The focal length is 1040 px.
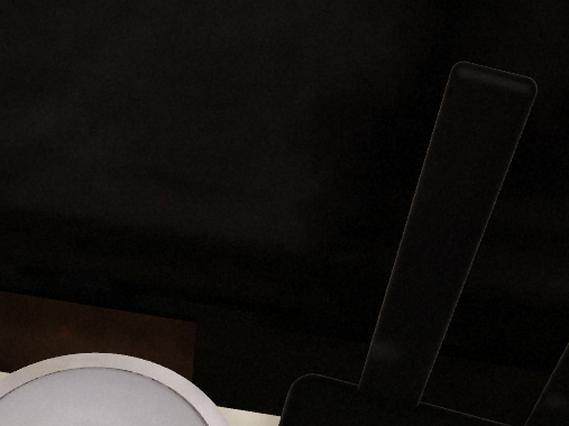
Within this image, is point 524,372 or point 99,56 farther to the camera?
point 524,372

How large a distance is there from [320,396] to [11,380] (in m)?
0.09

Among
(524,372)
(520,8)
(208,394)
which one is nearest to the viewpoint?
(520,8)

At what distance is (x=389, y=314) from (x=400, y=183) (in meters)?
0.05

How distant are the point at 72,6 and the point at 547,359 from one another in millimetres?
203

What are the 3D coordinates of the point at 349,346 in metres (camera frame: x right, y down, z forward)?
(0.025, 0.051, 0.393)

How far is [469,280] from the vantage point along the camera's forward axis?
34.6cm

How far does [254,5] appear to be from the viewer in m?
0.27

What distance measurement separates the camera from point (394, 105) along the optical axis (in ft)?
0.96

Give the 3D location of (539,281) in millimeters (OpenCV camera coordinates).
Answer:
(85, 23, 342)

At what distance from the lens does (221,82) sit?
0.970 feet

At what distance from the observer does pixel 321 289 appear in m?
0.36

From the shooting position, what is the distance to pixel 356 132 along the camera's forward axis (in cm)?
30.3

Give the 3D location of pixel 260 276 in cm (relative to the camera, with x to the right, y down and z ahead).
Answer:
(-0.8, 2.2, 35.7)

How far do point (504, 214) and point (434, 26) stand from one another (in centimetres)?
7.5

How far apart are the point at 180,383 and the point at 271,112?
0.08 metres

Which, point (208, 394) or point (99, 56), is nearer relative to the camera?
point (99, 56)

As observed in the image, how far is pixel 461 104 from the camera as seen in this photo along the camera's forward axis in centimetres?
23.0

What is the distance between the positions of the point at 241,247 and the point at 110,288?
5.3cm

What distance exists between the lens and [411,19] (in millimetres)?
271

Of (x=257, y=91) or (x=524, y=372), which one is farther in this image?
(x=524, y=372)

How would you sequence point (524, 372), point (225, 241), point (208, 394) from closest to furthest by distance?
point (225, 241), point (524, 372), point (208, 394)

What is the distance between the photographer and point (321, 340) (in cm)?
39.2
